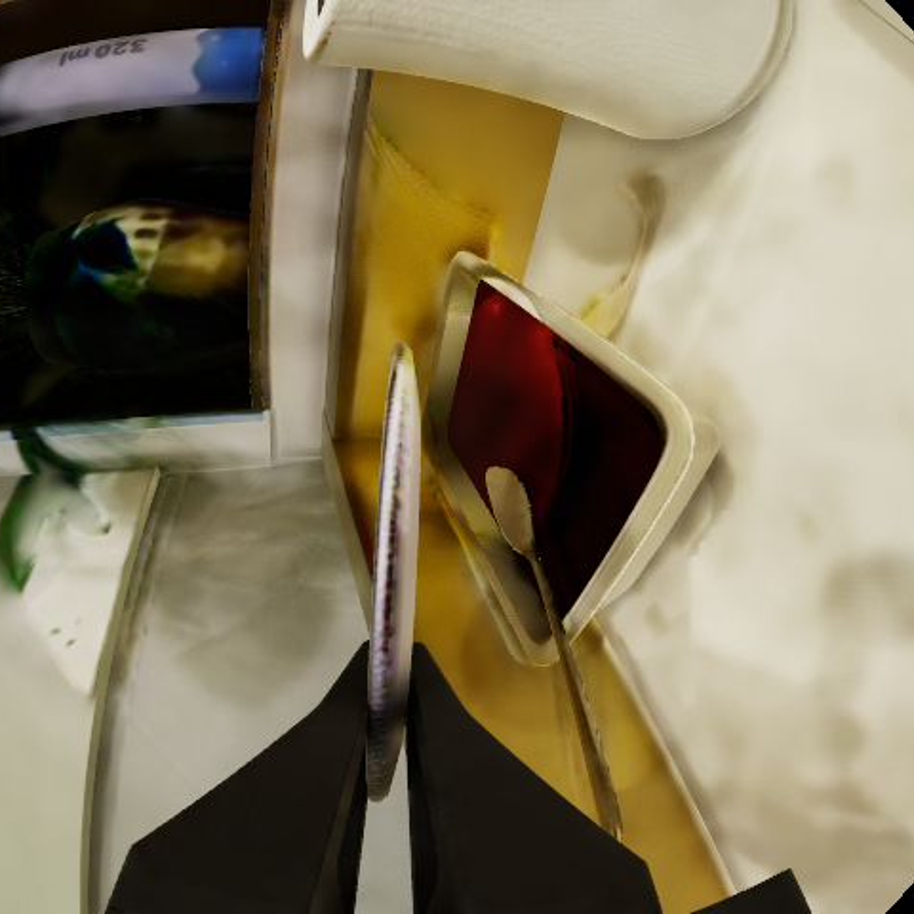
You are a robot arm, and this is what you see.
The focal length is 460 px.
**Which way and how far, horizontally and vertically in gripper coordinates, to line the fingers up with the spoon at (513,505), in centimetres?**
right: 5.8; down: 2.0

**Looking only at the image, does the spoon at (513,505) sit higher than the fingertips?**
yes

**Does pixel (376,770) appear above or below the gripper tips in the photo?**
below

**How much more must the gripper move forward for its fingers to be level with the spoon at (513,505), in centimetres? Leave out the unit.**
12.9

